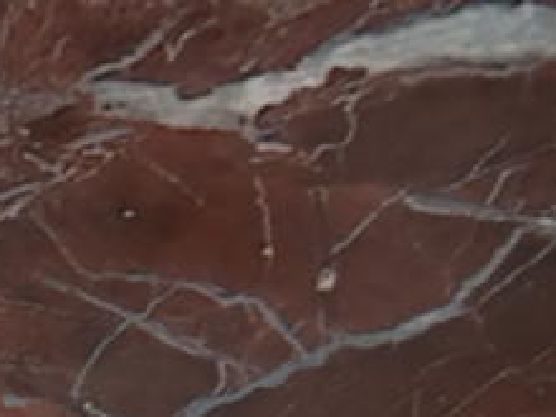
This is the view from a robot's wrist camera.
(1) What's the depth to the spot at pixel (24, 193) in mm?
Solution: 155 mm
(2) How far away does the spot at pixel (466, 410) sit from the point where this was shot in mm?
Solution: 184 mm
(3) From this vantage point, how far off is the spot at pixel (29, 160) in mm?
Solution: 153 mm
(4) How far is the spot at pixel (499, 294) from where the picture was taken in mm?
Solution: 174 mm
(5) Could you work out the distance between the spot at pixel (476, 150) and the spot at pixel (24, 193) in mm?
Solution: 81 mm
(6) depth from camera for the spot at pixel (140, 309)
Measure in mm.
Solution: 166 mm
